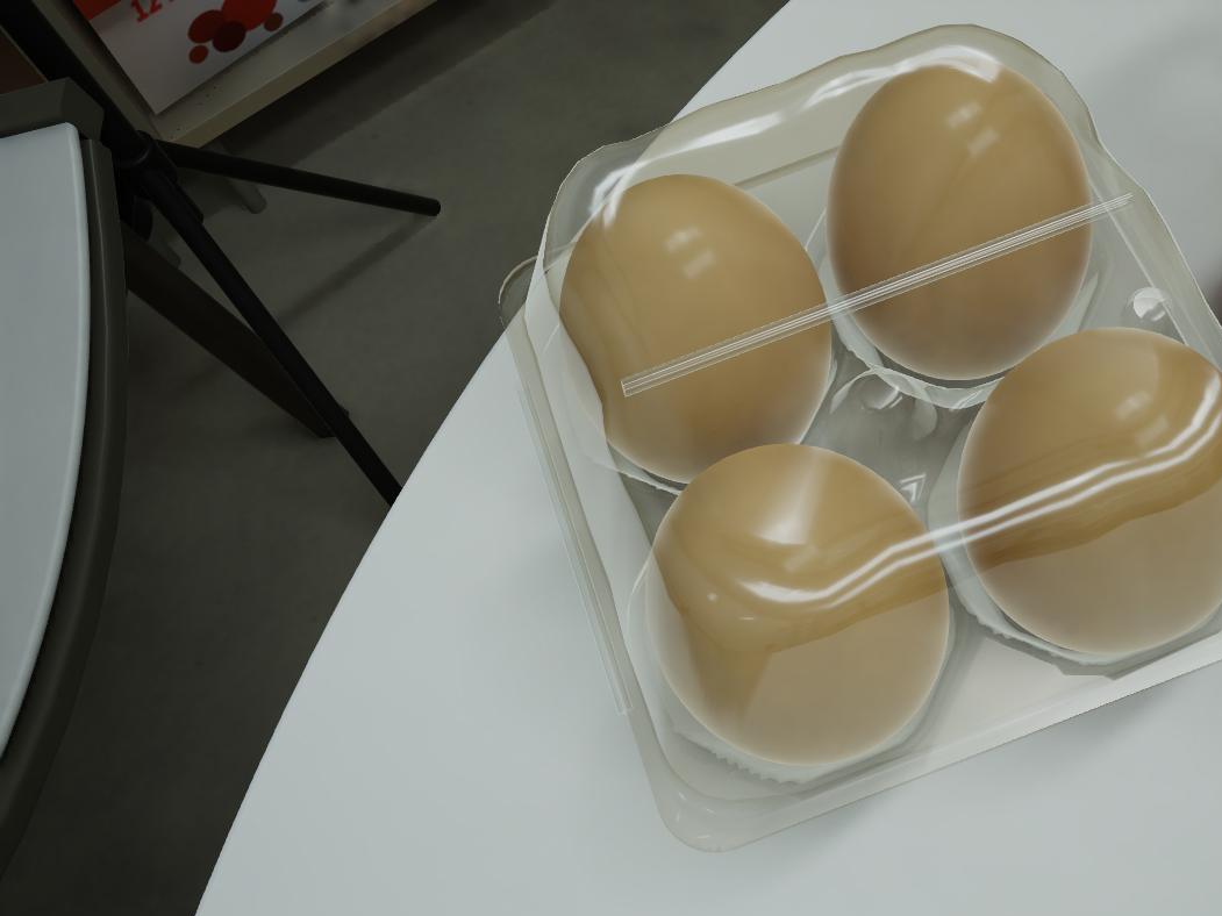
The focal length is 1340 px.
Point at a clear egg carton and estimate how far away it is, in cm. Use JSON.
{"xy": [986, 492], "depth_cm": 16.5}
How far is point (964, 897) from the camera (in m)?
0.212
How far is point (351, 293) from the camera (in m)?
1.169
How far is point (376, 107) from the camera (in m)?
1.259
